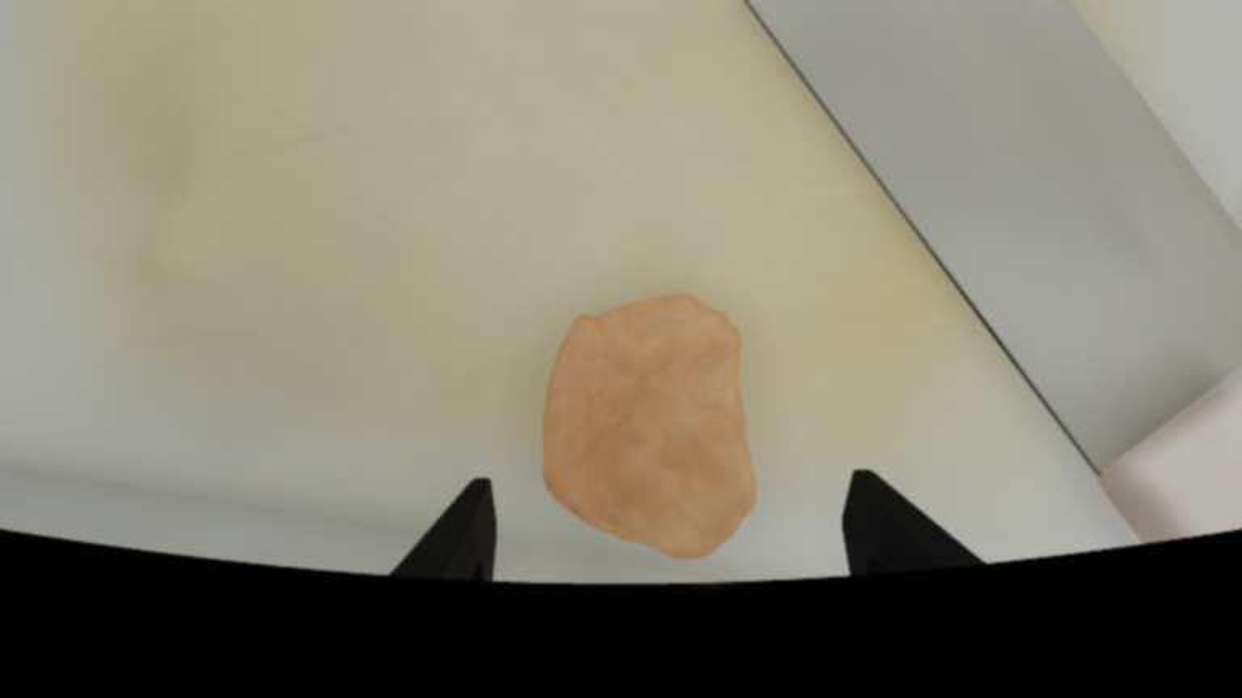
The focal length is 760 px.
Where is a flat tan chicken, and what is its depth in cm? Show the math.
Location: (689, 458)
Opposite edges: (631, 302), (656, 550)
Size in pixels = sqrt((656 - 631)^2 + (550 - 302)^2) = 249 px
Real size ≈ 4.8 cm
Depth = focal length * real size / size in pixels = 760 * 4.8 / 249 = 14.7 cm
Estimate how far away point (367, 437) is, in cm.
16.0
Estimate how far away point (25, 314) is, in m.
0.157
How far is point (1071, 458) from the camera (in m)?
0.161
